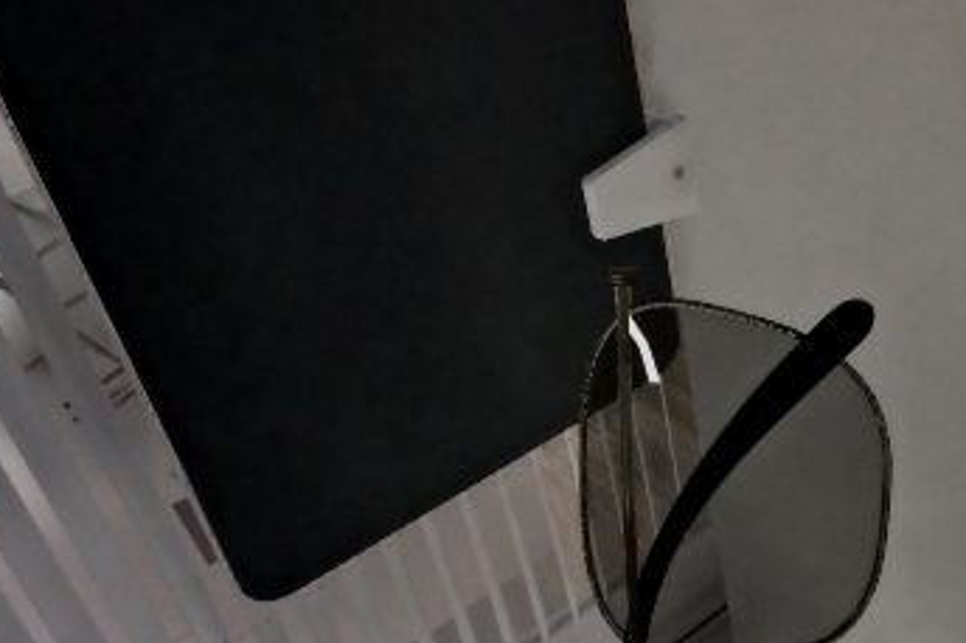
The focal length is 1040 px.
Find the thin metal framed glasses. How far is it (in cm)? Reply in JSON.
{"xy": [675, 509], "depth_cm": 14.3}
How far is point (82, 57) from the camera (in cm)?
33.0
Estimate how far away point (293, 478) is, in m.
0.425
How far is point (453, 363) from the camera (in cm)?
45.6
